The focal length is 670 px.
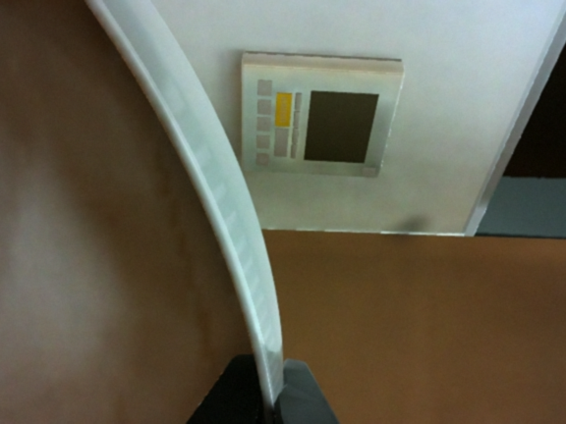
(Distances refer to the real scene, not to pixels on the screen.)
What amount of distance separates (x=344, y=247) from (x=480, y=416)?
0.200 meters

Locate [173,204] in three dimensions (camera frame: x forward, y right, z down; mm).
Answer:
(98, -16, -1)

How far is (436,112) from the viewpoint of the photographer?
1.778ft

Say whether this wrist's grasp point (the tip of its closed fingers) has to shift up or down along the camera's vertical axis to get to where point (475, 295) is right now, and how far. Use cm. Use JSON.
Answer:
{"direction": "down", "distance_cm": 5.2}

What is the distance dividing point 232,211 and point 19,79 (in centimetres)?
4.8

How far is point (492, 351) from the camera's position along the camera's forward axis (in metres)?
0.599

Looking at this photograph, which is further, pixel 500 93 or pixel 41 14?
pixel 500 93

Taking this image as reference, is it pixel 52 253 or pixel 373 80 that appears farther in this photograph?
pixel 373 80

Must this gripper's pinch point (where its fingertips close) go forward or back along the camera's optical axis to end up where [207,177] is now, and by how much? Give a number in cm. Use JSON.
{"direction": "back", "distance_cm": 3.1}

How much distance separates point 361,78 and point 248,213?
0.429 metres

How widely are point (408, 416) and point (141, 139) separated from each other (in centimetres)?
51.8

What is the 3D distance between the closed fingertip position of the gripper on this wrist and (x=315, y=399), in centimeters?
2.0

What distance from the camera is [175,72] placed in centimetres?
7.3

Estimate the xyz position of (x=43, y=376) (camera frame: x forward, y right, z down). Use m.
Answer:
(0.132, -0.048, 0.033)

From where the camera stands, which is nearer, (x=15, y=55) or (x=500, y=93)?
(x=15, y=55)

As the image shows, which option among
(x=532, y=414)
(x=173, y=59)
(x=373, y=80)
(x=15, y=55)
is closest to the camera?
(x=173, y=59)

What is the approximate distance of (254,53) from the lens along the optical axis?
1.627ft

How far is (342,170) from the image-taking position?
0.579 meters

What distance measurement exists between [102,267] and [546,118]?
1.839 feet

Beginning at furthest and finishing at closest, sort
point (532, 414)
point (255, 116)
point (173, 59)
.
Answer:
point (532, 414), point (255, 116), point (173, 59)

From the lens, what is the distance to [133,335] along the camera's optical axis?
115 mm

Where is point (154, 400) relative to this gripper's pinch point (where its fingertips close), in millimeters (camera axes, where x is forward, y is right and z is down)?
(21, -21, 7)

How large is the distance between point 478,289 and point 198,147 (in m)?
0.607

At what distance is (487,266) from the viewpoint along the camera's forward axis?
25.74 inches

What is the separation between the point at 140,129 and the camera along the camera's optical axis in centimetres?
9.5

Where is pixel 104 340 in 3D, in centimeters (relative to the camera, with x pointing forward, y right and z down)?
(11.9, -3.2, 2.3)

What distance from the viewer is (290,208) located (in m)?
0.651
